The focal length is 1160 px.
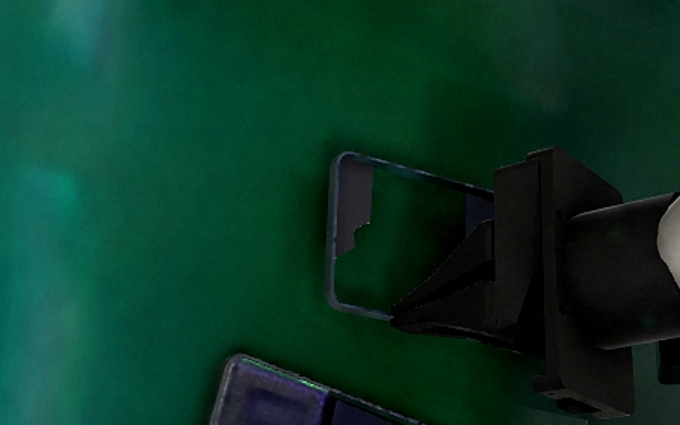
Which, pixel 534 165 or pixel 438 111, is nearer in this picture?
pixel 534 165

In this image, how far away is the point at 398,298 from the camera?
55.7 centimetres

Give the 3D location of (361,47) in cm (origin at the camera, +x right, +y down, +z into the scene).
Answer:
(1.1, -8.5, 59.4)

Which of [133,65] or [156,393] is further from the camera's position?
[133,65]

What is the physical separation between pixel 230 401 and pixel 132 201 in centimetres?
9.5

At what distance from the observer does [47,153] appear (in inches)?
19.45

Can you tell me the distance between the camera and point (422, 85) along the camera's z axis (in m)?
0.61

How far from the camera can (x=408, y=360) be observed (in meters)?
0.55

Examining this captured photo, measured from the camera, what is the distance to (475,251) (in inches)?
18.76

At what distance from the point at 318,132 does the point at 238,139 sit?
4.4 centimetres

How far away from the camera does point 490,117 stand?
2.045 feet

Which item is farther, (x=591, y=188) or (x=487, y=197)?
(x=487, y=197)

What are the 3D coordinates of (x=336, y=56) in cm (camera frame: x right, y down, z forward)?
(-0.2, -7.8, 58.4)

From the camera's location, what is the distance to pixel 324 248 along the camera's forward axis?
0.55 meters

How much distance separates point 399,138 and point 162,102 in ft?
0.41

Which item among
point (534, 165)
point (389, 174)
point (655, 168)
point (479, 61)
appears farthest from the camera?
point (655, 168)

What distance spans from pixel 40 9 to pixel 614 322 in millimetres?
279

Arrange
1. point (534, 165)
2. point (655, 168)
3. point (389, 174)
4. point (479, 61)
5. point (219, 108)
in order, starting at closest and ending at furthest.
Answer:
point (534, 165) → point (219, 108) → point (389, 174) → point (479, 61) → point (655, 168)

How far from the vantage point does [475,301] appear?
468 mm

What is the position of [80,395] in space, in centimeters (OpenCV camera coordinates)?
(-10.2, 7.3, 46.9)

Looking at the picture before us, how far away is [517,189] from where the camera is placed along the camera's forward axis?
1.545ft

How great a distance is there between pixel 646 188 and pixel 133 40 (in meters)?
0.31

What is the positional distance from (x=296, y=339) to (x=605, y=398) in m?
0.14
